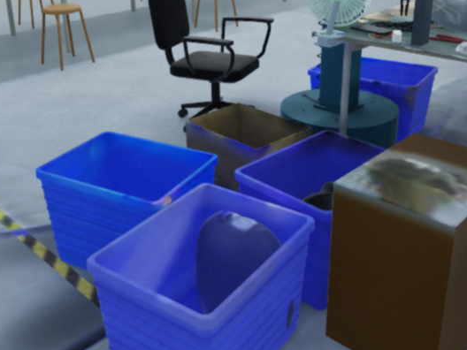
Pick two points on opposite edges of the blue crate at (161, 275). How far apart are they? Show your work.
Physical size ≈ 55.5 cm
Edge pixels: (132, 228), (279, 349)
Apparent size = √((279 − 132)² + (349 − 228)²) = 190 px
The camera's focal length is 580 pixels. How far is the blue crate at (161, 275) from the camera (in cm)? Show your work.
Depth = focal length × physical size / apparent size = 580 × 55.5 / 190 = 169.4 cm
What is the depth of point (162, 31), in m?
3.22
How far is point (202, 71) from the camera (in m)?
3.14
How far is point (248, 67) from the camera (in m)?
3.19
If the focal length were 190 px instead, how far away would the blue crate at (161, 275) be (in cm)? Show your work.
Depth = focal length × physical size / apparent size = 190 × 55.5 / 190 = 55.5 cm
